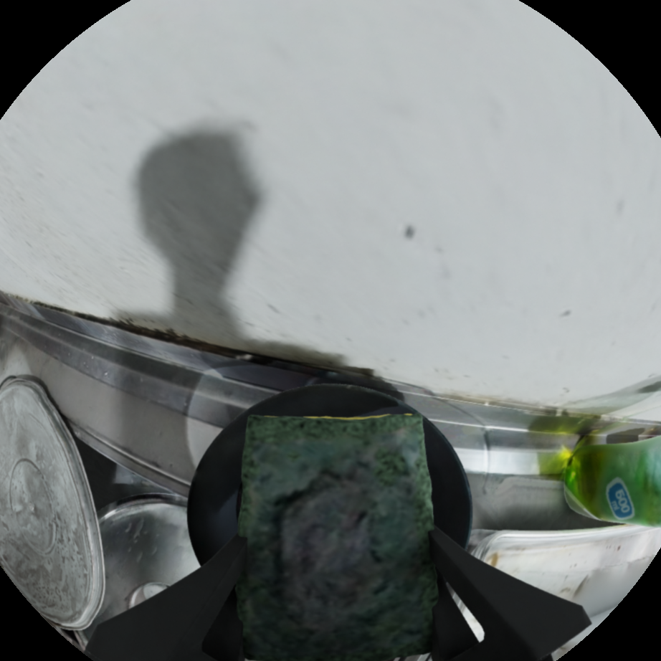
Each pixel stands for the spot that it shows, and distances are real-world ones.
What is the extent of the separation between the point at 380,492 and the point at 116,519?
353 millimetres

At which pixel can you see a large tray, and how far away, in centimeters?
(517, 541), 11.0 centimeters

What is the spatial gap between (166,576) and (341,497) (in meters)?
0.28

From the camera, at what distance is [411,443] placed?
0.10 meters

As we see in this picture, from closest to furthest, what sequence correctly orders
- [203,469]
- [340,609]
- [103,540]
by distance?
[340,609] < [203,469] < [103,540]

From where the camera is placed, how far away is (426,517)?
0.254ft

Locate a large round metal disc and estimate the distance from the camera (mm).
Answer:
[31,425], 161 mm

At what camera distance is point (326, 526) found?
0.249ft

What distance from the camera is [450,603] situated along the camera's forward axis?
55mm

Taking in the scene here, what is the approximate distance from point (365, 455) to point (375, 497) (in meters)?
0.02

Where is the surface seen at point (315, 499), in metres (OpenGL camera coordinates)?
(-0.005, -0.059, -0.082)

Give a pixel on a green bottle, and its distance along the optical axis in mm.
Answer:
(589, 488), 118 mm

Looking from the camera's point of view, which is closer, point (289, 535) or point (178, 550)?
point (289, 535)

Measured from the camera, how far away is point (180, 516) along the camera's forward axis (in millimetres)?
231

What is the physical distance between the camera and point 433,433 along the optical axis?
125mm

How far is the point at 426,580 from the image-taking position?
0.06 meters

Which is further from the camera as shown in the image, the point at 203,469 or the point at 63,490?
the point at 63,490

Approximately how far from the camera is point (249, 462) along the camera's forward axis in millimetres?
87

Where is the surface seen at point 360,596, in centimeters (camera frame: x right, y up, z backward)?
(1.1, -8.9, -5.9)

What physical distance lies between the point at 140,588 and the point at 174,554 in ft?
0.22
